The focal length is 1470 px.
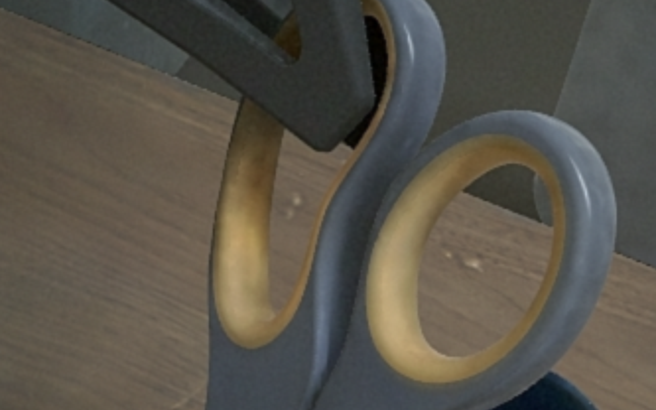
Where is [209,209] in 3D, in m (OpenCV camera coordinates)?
(-0.052, 0.002, 0.661)

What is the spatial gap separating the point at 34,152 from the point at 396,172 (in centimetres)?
45.0

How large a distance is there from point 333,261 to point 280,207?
0.407m

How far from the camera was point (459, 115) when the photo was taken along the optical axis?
1.809m

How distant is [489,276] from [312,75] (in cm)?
39.6

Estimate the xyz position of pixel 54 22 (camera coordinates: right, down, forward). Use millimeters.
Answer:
(-274, -183, 1512)

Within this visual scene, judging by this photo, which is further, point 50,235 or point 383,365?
point 50,235

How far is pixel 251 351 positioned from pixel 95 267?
1.274ft

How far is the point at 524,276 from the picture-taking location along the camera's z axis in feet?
2.102

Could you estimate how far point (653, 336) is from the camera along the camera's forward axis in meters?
0.623

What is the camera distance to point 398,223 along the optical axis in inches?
9.66

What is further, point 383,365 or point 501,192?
point 501,192

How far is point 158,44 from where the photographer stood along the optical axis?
5.756ft

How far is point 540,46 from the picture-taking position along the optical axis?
1.876 metres

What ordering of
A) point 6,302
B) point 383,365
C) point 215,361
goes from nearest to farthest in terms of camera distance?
point 383,365
point 215,361
point 6,302

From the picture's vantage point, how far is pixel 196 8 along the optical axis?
10.65 inches

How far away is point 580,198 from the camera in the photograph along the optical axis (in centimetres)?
22.0
